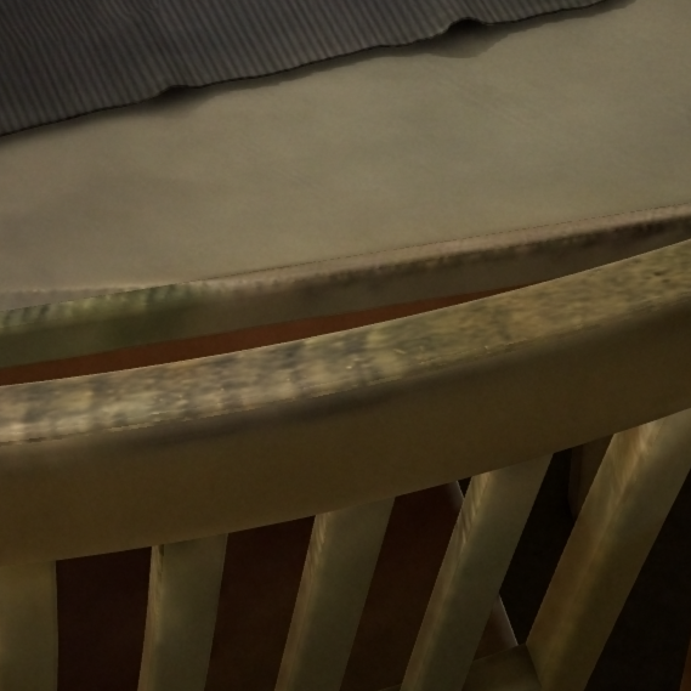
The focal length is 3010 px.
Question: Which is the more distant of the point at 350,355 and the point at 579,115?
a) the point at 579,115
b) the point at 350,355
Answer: a

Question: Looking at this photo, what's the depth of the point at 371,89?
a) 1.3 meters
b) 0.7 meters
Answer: a

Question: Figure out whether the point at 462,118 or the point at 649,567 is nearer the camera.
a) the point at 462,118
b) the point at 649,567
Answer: a

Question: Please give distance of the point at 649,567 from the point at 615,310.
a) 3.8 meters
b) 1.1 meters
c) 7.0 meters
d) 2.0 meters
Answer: b

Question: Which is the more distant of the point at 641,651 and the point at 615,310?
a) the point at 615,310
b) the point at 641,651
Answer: b

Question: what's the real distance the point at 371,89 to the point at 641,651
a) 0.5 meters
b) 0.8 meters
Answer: b

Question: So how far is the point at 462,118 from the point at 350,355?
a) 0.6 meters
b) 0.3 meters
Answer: b

